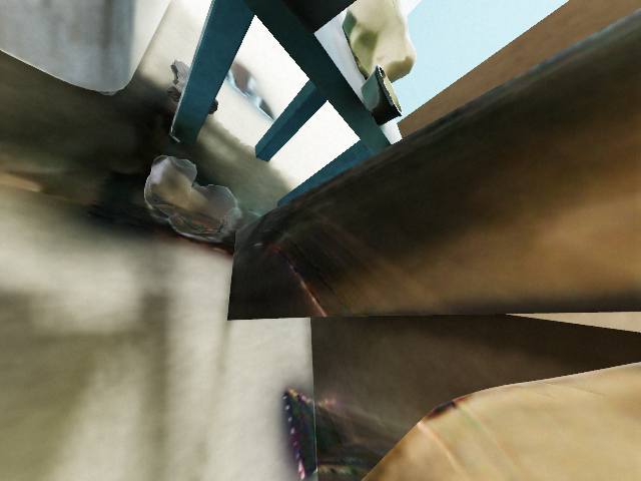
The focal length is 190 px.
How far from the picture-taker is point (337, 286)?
0.193 meters

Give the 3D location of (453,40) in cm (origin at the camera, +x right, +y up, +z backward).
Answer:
(71.4, 107.5, -102.0)

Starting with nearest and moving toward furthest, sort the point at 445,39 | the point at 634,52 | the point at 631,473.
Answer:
the point at 631,473 → the point at 634,52 → the point at 445,39

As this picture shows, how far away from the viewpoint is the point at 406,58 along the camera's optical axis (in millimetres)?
267

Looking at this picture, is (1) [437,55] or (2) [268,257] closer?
(2) [268,257]

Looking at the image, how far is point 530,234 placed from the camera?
0.350 feet

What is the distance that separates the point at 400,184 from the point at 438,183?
3.0cm

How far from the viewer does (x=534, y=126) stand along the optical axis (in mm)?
115

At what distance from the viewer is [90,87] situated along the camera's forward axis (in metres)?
0.268

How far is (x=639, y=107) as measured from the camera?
9.1 cm

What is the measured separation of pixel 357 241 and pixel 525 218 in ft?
0.375

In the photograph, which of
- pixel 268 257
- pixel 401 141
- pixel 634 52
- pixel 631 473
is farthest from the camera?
pixel 268 257

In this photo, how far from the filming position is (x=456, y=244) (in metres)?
0.130

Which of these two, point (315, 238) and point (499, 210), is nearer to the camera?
point (499, 210)

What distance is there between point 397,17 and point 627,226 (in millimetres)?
334

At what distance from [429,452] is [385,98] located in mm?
335

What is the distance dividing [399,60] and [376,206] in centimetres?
24.4

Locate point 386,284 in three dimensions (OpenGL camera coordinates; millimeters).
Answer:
(55, -36, -158)

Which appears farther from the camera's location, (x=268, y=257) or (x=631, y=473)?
(x=268, y=257)

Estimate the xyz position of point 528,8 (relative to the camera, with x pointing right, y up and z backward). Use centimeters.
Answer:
(89.3, 99.6, -81.4)

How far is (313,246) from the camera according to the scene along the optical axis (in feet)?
0.758

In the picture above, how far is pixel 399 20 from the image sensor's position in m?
0.250

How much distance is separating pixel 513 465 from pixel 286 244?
0.820 ft
